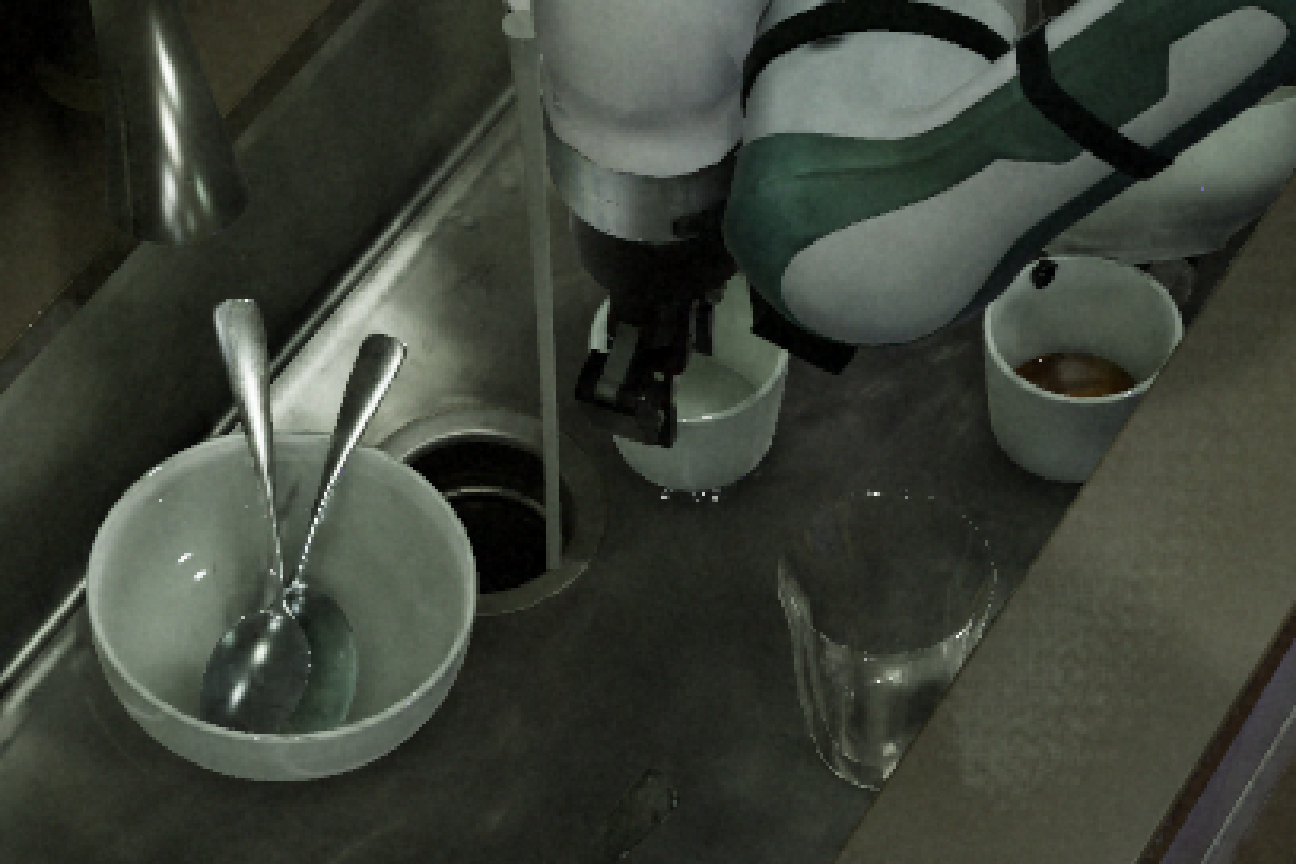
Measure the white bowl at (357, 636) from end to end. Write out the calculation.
Physical size ~ 16.5 cm
Opposite edges: (85, 605), (476, 605)
Size in pixels = 476 - 85 = 391 px
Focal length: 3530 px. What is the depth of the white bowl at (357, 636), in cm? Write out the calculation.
Distance from the camera = focal length * physical size / size in pixels = 3530 * 16.5 / 391 = 149.0 cm
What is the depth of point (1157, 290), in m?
1.578
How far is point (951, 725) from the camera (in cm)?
130.1
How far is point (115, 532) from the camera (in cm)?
150.6
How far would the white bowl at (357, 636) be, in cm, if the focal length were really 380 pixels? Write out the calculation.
Distance from the camera = focal length * physical size / size in pixels = 380 * 16.5 / 391 = 16.0 cm
